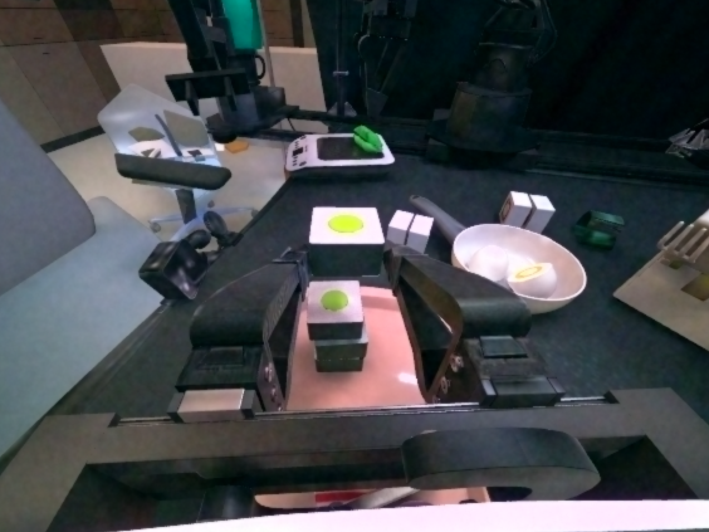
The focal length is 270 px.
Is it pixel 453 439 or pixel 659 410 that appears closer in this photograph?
pixel 453 439

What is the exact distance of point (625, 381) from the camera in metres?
0.219

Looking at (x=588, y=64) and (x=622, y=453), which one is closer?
(x=622, y=453)

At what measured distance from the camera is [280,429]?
0.057 m

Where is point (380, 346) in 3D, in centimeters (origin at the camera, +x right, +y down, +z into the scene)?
(2.0, 6.9, 22.7)

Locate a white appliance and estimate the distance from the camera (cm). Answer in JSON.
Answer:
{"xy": [333, 159], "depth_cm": 44.3}

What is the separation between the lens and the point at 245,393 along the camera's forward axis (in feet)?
0.202

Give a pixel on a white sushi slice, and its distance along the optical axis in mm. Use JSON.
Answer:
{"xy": [514, 211], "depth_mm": 351}

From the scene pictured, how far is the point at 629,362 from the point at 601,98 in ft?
2.018

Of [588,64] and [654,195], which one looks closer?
[654,195]

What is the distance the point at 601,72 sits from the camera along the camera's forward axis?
0.554 metres

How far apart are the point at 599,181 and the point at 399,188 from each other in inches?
14.00

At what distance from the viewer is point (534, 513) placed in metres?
0.035

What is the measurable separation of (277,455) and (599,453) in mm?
91

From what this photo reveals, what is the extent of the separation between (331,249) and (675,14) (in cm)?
77.9

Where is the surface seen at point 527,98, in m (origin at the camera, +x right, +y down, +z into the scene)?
(0.286, -0.280, 0.468)

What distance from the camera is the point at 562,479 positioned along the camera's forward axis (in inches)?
1.85

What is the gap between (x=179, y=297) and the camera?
0.248m

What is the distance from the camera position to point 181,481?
6.8 centimetres

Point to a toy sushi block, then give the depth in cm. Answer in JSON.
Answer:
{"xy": [335, 310], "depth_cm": 17.5}
